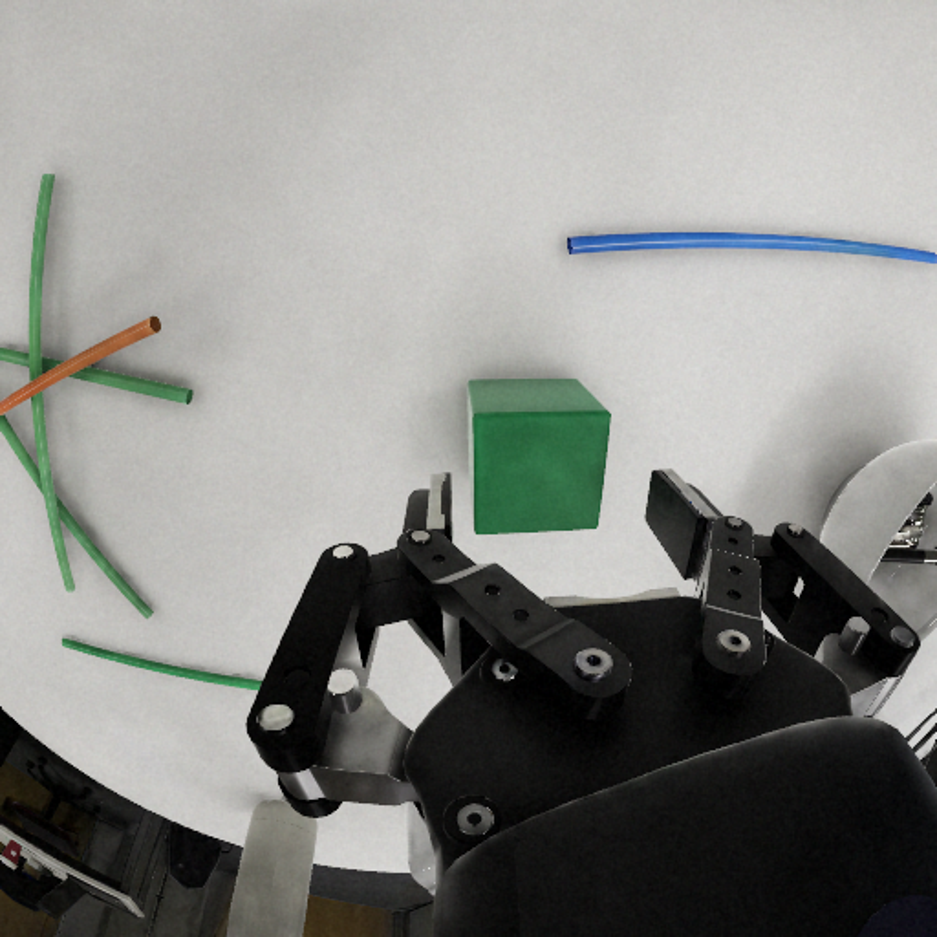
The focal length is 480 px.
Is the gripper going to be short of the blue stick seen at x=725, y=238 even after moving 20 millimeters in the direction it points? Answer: Yes
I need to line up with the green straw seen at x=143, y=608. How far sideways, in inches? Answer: Left 9.3 inches
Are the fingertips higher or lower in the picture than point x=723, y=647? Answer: Higher
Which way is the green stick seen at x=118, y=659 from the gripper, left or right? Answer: Left
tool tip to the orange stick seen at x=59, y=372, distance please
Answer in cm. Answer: About 23.0 centimeters
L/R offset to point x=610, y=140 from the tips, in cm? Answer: Right 3.3 centimeters
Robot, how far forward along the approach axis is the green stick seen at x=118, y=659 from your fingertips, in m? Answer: About 0.048 meters
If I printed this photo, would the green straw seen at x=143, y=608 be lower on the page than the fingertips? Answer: Yes
